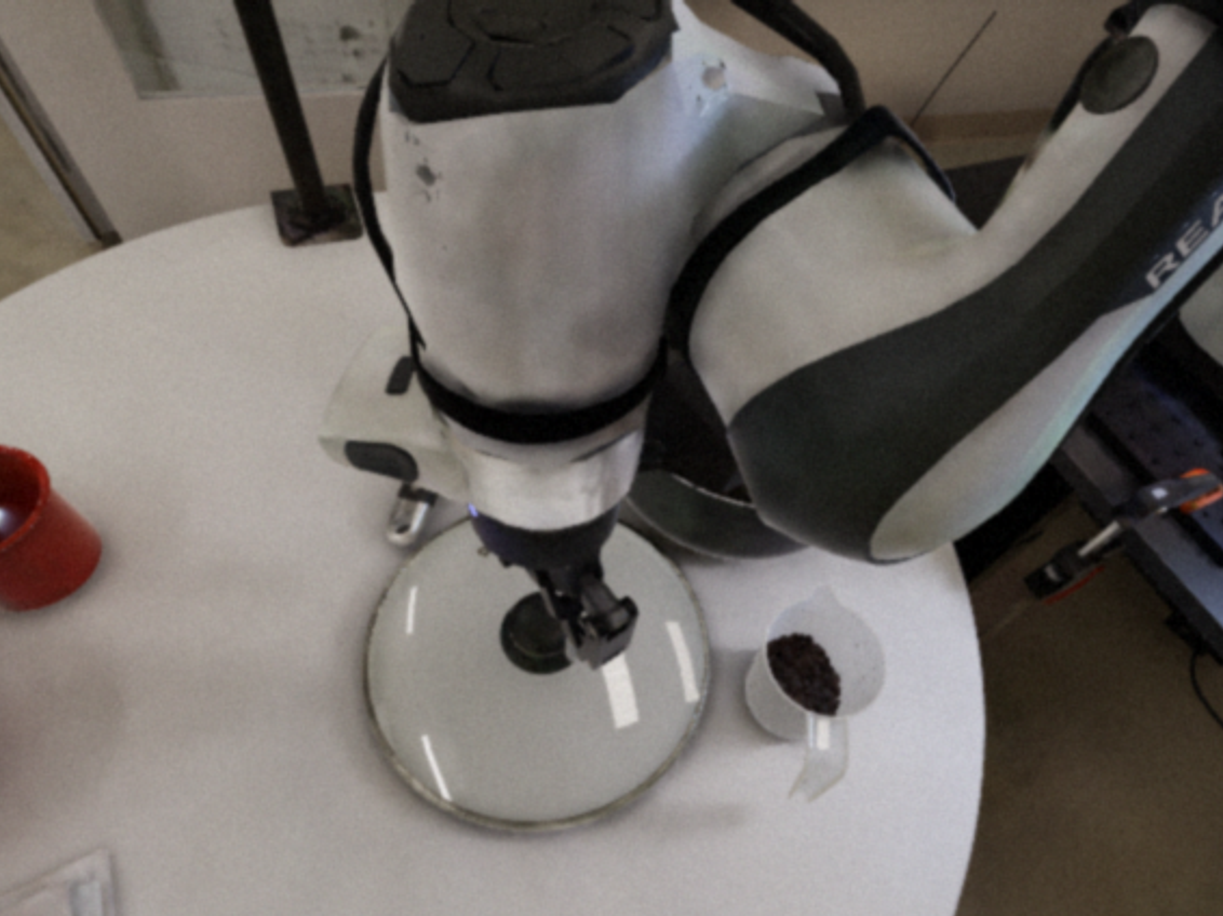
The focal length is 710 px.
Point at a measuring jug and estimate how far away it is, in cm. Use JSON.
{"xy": [861, 659], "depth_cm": 49.4}
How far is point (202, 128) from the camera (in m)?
1.479
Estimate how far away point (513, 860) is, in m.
0.450
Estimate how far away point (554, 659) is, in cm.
48.3
